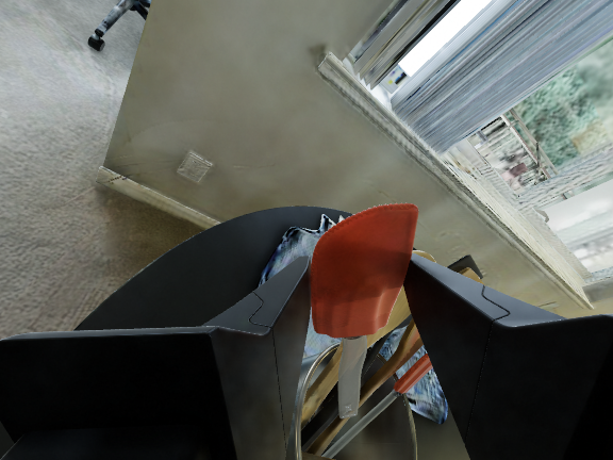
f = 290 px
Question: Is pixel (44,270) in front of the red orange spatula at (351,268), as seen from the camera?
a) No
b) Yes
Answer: a

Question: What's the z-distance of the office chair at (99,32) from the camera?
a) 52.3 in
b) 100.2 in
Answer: a

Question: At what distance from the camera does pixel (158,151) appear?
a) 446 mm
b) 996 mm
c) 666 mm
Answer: b

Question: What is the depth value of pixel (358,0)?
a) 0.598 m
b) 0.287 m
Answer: a

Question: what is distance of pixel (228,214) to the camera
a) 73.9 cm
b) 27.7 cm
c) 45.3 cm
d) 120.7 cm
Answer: d

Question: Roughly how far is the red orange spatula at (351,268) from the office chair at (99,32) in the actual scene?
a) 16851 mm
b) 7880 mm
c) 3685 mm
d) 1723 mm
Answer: d

